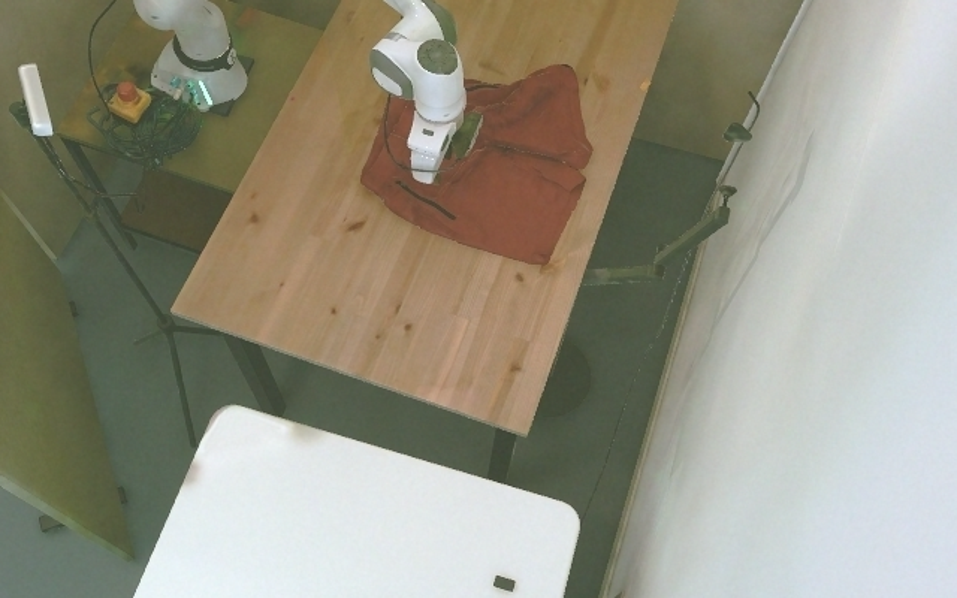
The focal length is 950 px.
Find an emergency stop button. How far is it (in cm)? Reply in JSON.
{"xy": [127, 94], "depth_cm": 213.9}
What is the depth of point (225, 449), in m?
1.719
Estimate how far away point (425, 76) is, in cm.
159.8
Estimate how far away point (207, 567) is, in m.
1.630
